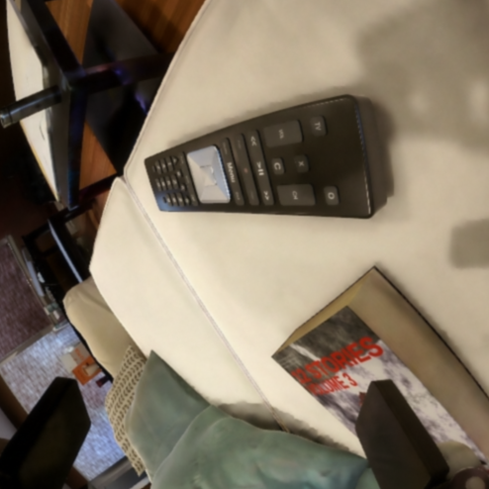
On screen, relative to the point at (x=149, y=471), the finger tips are higher.
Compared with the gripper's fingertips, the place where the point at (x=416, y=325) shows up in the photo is higher.
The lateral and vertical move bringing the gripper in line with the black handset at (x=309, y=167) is 34 millimetres right and 68 millimetres up.
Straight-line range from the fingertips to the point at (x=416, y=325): 106 millimetres.
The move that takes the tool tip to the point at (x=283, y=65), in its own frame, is 28 millimetres right, 120 millimetres up and 64 millimetres forward.
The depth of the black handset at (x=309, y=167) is 108 millimetres.
